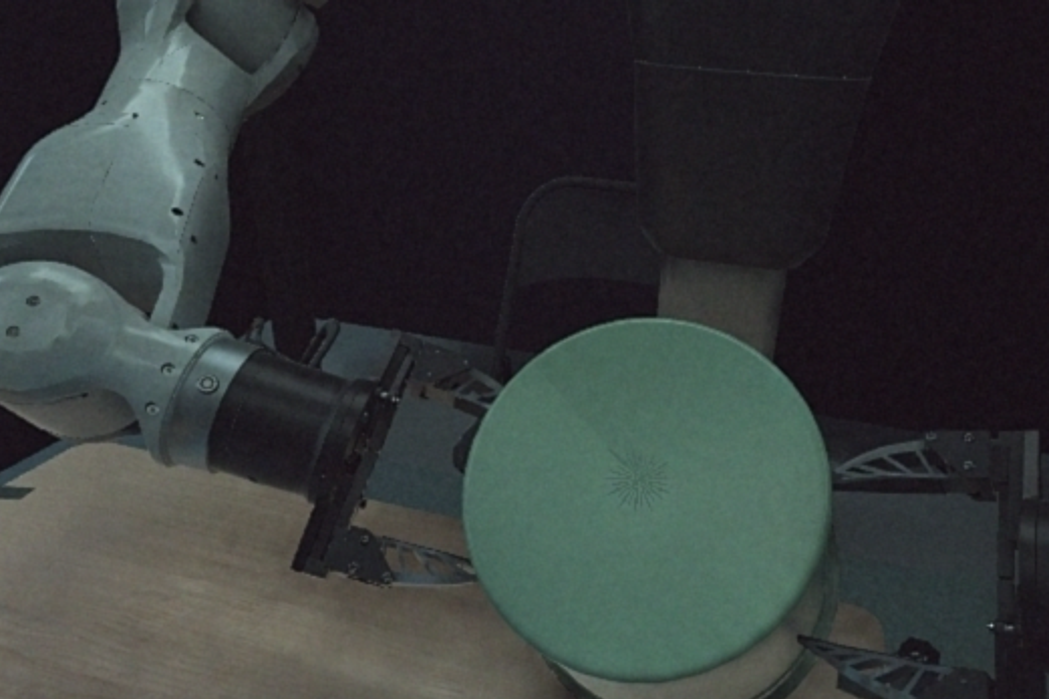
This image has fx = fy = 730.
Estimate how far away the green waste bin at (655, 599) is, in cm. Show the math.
Actual span ≈ 16.1 cm
Edge pixels: (463, 521), (831, 521)
Span in the image = 831 - 463 = 368 px
Distance from the camera = focal length · actual span / span in the image = 730 · 16.1 / 368 = 31.9 cm
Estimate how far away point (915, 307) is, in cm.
166.7
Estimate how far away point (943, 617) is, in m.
1.443
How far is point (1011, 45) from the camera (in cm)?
142.7
